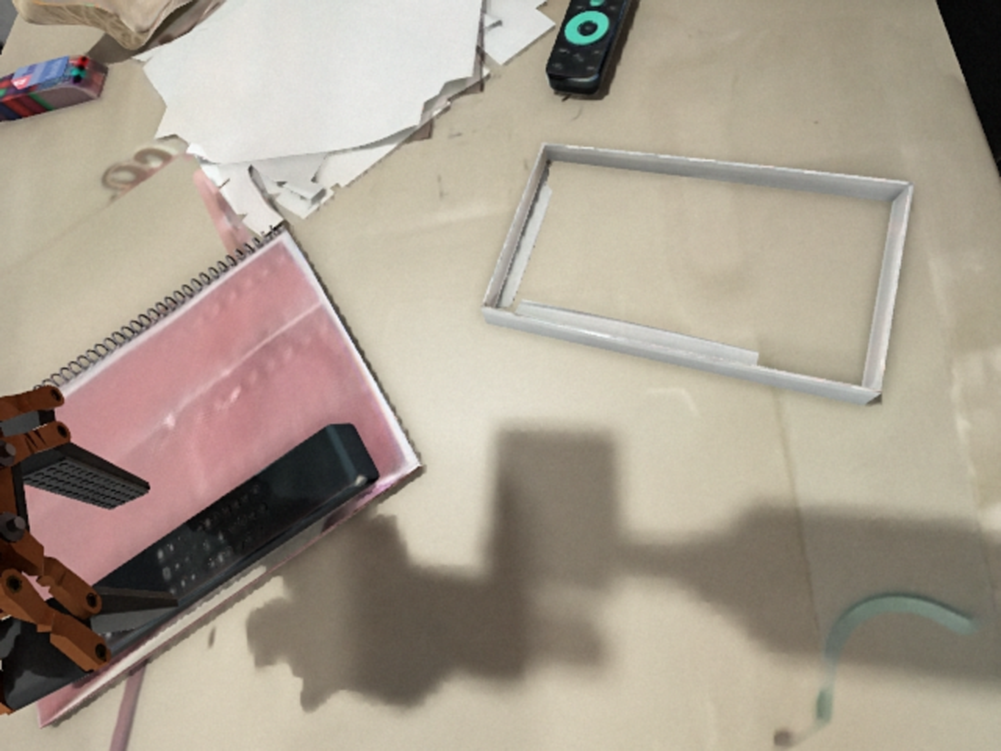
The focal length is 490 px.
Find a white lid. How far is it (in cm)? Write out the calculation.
Location: (566, 327)
Endpoints: (508, 233), (896, 295)
Apparent span = √((896 − 508)² + (295 − 233)²) = 393 px
Real span ≈ 23.3 cm
Distance = focal length × real span / apparent span = 490 × 23.3 / 393 = 29.1 cm
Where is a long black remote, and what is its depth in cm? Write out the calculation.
Location: (301, 479)
Endpoints: (208, 505), (249, 566)
Apparent span = √((249 − 208)² + (566 − 505)²) = 73 px
Real span ≈ 4.6 cm
Distance = focal length × real span / apparent span = 490 × 4.6 / 73 = 30.9 cm
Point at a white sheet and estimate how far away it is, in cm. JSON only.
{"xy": [355, 160], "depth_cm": 39.6}
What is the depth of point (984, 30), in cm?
36.8
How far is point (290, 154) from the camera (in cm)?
40.9
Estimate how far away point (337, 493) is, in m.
0.290
